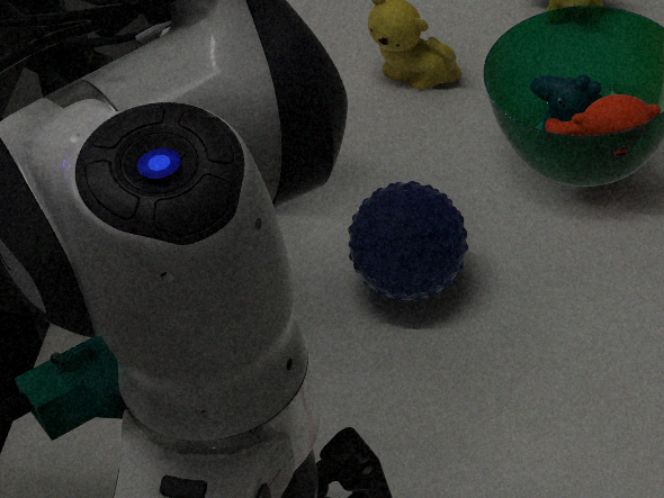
Query: The yellow toy at [420, 54] closer than 100 inches to the lens? Write 1 for yes and 0 for no.
Result: 1
Query: How far is point [595, 295] from me, looking through this camera? Roughly is fine.
Result: About 44 inches.
Query: Would you say the dark blue ball at [392, 244] sits under 18 inches away from the camera? Write 1 for yes and 0 for no.
Result: 0
Query: Quick check: how far is the dark blue ball at [392, 244] from the yellow toy at [420, 54]? Roughly is fine.
Result: Just about 10 inches.
Query: Distance of the green bowl at [651, 78] from the lens? Roughly is fine.
Result: 47 inches or so.
Query: For my depth test, please say which of point [274, 412] and point [530, 225] is the farther object.
Result: The more distant is point [530, 225].
Query: How much more remote from the camera is point [288, 229] than point [313, 473]? Roughly is fine.
Result: Approximately 17 inches.
Query: So how far away from us is point [360, 83] in this picture? Roughly is fine.
Result: About 51 inches from the camera.
